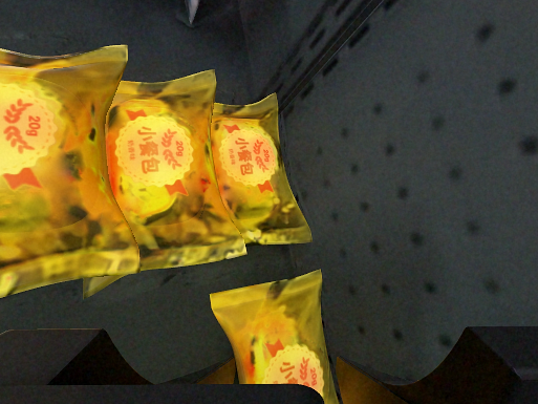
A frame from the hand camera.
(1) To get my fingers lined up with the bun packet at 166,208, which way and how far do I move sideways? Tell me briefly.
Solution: Just about 6.3 centimeters left.
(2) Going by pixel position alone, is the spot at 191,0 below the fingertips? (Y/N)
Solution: N.
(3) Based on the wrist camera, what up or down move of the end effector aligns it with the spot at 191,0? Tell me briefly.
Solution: Shift 23.3 centimeters up to line up.
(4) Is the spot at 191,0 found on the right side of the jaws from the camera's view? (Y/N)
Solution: N
